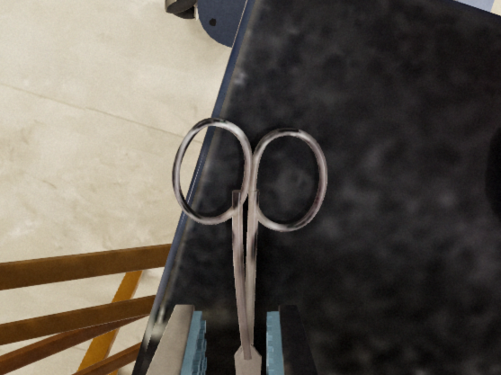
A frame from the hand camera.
Q: Is pixel (x=388, y=305) positioned to the left or right of the gripper in this frame? Answer in JSON.
A: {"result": "right"}
Q: How far laterally do the gripper fingers have to travel to be aligned with pixel (x=235, y=301) (cm)? Answer in JSON. Count left as positive.
A: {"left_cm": 0.1}
Q: tool tip to pixel (x=424, y=107), in tool frame
Give it in cm. Answer in JSON. Use signs: + is left and down and forward.
A: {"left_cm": -5.0, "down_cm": -5.9, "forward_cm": 2.4}
Q: Advance the TCP 1 centimeter along its approach direction: would it remain short of pixel (x=235, y=301)? Answer in JSON.
A: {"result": true}
